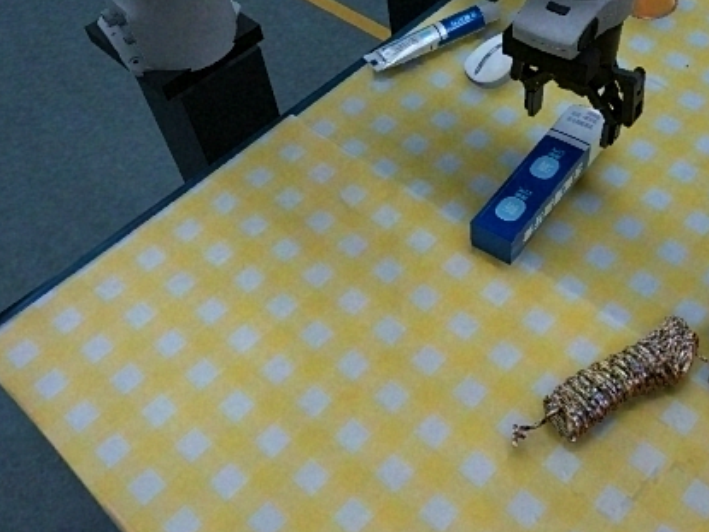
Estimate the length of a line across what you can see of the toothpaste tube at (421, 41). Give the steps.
True size ~ 17.0 cm
Opposite edges: (369, 64), (483, 15)
Apparent size = sqrt((483 - 369)**2 + (64 - 15)**2) = 124 px
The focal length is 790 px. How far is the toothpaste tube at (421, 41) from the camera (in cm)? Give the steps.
Depth = focal length * true size / apparent size = 790 * 17.0 / 124 = 108.3 cm
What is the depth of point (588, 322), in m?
0.813
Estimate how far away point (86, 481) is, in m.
0.754
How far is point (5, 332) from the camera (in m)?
0.861
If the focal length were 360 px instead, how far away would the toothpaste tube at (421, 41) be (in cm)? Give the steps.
Depth = focal length * true size / apparent size = 360 * 17.0 / 124 = 49.4 cm
